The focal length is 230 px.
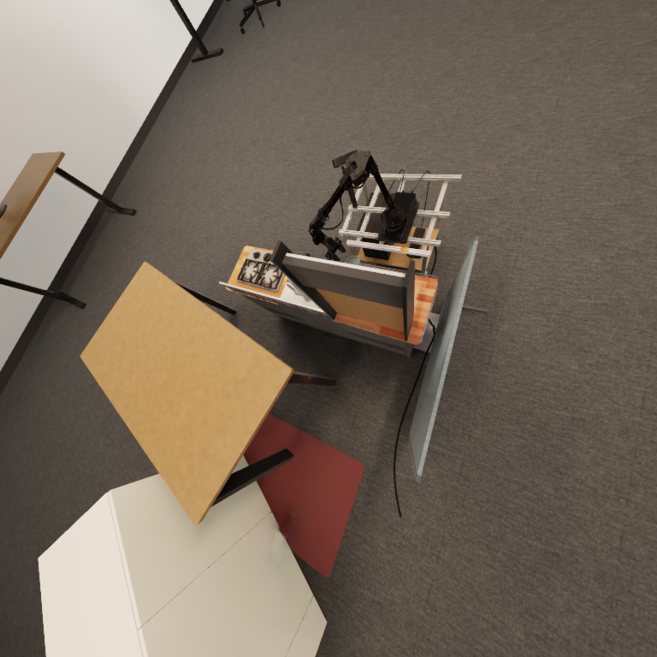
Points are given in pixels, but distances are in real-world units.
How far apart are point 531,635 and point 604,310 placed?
1504mm

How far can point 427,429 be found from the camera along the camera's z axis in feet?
2.31

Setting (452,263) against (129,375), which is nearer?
(129,375)

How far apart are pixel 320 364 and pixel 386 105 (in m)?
2.32

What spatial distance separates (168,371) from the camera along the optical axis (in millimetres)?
1027

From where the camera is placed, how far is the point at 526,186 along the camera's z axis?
1.43 meters

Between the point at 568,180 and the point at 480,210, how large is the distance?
0.48m

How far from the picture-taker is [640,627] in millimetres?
871

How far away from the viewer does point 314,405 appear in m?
1.50

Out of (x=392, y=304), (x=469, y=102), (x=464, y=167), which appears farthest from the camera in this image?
(x=469, y=102)

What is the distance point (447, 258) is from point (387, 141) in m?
1.21

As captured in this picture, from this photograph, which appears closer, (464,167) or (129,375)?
(129,375)

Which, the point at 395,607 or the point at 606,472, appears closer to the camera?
the point at 606,472

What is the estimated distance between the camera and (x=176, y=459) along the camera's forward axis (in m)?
0.89

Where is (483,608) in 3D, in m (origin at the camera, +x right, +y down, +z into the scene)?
(0.699, 1.261, 1.016)

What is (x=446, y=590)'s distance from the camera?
3.511 feet

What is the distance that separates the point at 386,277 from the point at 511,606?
157.4 cm

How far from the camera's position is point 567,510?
1.01 m

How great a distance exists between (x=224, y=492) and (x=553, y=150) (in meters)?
2.62

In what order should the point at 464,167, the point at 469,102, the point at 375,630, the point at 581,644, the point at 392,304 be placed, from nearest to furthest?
the point at 392,304 → the point at 581,644 → the point at 375,630 → the point at 464,167 → the point at 469,102

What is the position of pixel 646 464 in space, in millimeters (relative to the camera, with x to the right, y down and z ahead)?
(1368, 587, 971)

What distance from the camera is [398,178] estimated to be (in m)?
1.14

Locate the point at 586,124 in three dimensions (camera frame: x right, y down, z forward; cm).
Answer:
(160.9, -127.3, 140.8)
